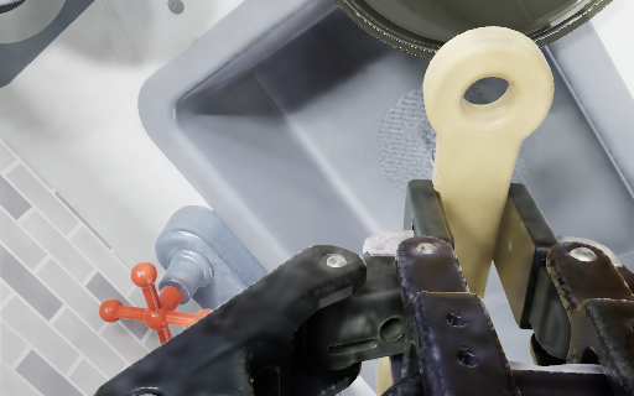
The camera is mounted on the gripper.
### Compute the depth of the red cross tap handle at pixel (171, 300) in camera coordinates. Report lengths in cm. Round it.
around 28 cm

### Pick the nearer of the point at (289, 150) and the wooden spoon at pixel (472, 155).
the wooden spoon at pixel (472, 155)

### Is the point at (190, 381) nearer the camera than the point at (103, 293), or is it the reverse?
the point at (190, 381)

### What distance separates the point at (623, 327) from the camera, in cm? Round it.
around 9 cm

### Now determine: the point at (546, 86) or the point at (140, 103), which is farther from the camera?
the point at (140, 103)

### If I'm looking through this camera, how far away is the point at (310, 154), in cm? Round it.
around 35 cm

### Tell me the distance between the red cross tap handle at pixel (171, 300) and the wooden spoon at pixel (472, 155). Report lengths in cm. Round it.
around 18 cm

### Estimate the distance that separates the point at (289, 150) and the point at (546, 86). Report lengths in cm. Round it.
around 21 cm

